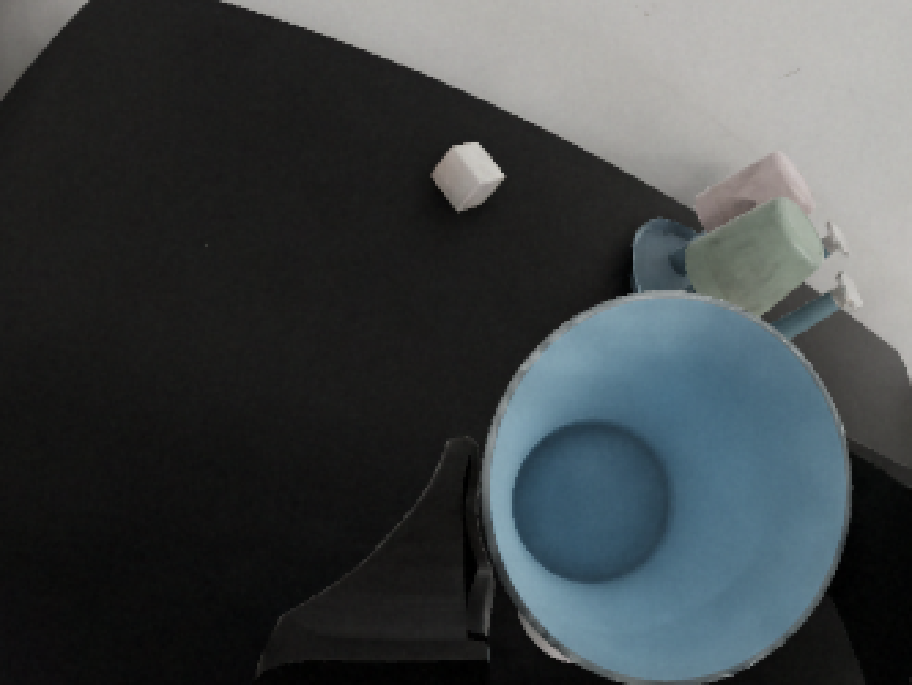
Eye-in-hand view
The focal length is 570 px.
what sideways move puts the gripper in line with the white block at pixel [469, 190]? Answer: Roughly 3.1 centimetres to the left for the white block at pixel [469, 190].
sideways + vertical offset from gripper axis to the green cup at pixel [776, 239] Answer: 16.4 centimetres to the right and 1.4 centimetres up.
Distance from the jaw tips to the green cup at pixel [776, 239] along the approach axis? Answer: 22.2 centimetres or so.
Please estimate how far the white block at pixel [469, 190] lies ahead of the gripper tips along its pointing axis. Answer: 26.7 centimetres.
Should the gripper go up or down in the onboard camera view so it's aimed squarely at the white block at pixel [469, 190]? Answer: Move the hand up.
